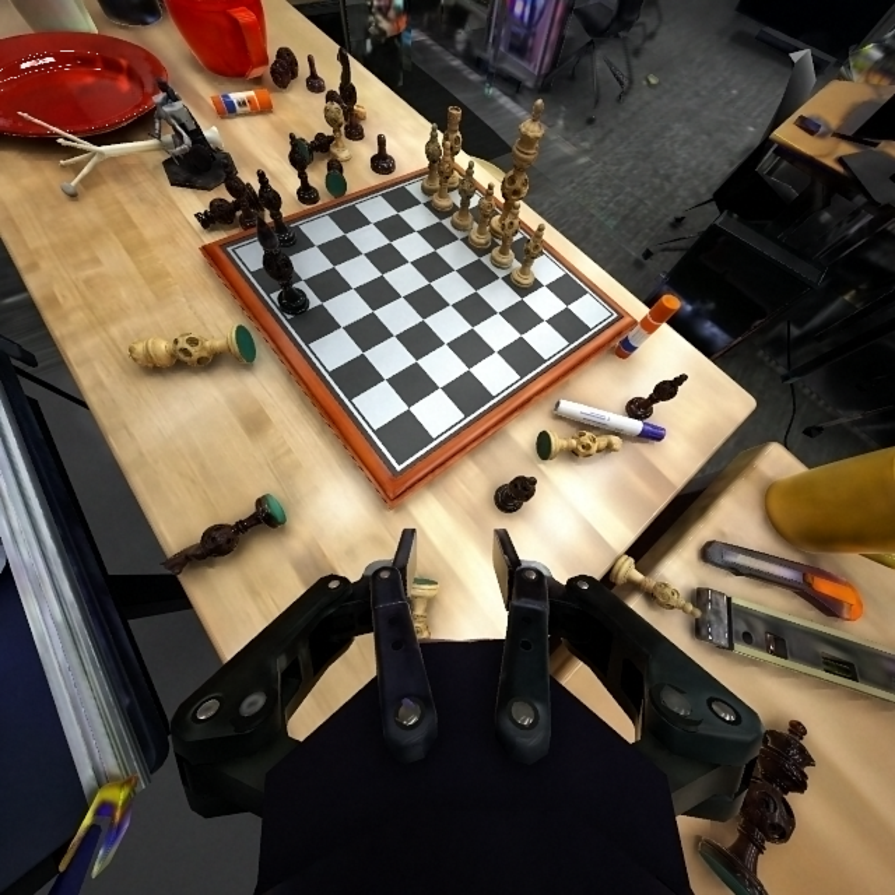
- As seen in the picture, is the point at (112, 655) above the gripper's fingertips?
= no
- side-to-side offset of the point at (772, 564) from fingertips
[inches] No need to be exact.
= 12 right
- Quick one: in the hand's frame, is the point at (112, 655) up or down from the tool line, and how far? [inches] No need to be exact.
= 7 down
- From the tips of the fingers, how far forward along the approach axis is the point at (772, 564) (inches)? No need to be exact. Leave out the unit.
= 4
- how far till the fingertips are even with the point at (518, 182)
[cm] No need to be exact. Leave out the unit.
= 26
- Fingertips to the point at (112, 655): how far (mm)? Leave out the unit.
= 380
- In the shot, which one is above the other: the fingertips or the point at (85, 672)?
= the fingertips
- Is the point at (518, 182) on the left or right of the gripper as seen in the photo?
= right
